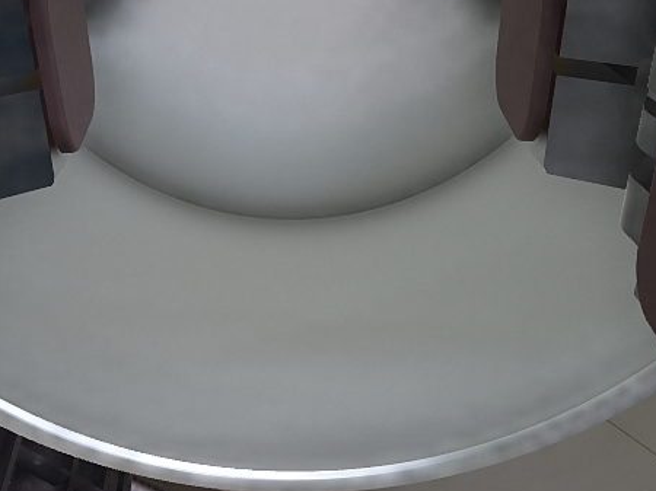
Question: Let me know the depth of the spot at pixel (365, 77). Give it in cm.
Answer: 17.7 centimeters from the camera.

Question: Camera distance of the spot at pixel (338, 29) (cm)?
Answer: The depth is 17.0 centimeters.

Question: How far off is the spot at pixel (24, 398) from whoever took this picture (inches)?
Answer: 5.3 inches, roughly.

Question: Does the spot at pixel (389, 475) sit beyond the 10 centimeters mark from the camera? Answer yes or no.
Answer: yes

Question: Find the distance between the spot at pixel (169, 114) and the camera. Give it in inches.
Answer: 7.1 inches, roughly.

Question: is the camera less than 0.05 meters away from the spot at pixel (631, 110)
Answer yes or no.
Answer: no

